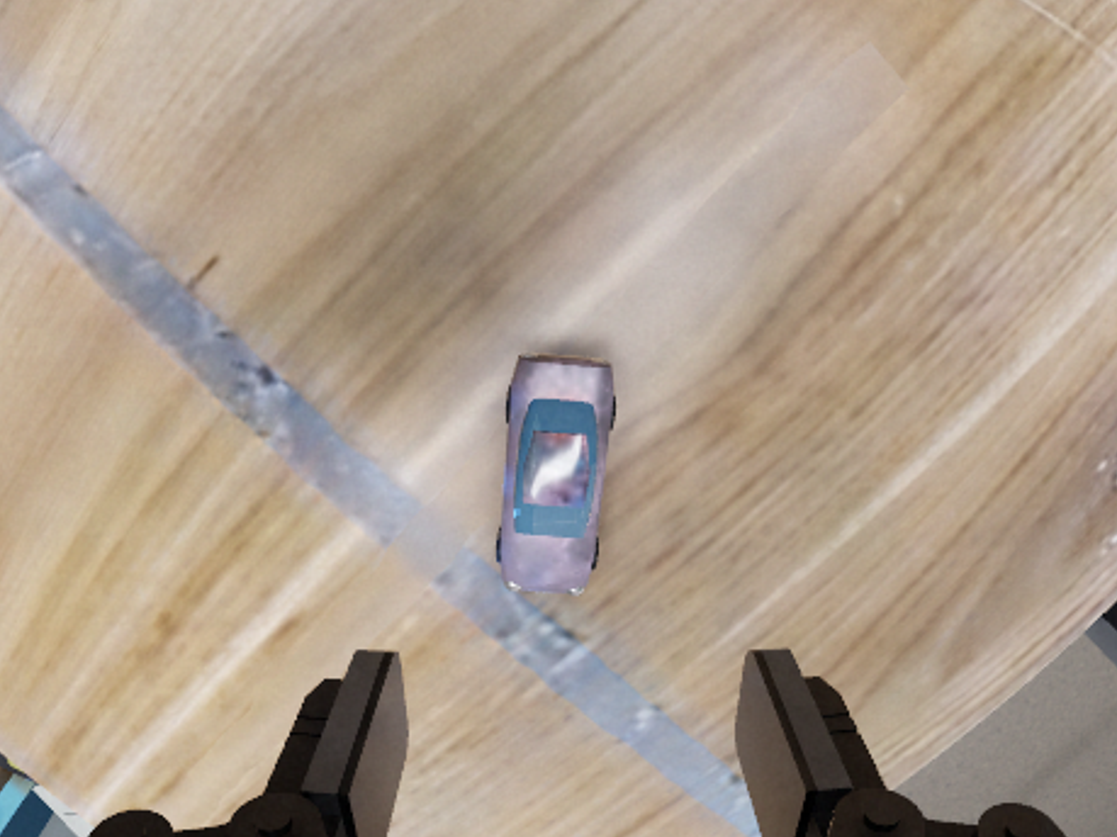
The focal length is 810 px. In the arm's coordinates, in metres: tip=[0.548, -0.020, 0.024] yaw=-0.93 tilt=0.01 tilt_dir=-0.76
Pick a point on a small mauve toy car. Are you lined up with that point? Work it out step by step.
Small mauve toy car: pixel (565, 531)
Going straight down, the gripper lands at: (563, 498)
Offset right in the picture ≈ 0.000 m
Offset up in the picture ≈ -0.011 m
Picture right, in the arm's axes = (cos(yaw), sin(yaw)) = (cos(-0.93), sin(-0.93)) = (0.598, -0.802)
Picture up, in the arm's axes = (-sin(yaw), cos(yaw)) = (0.802, 0.598)
Move = offset right × picture right + offset up × picture up = 0.000 × (0.598, -0.802) + (-0.011) × (0.802, 0.598) = (-0.009, -0.007) m
Target = tip + move = (0.548, -0.020) + (-0.009, -0.007) = (0.539, -0.027) m
Length of the move = √((-0.009)² + (-0.007)²) = 0.011 m
Lined up (within 0.02 m)? 0.011 < 0.02, so yes
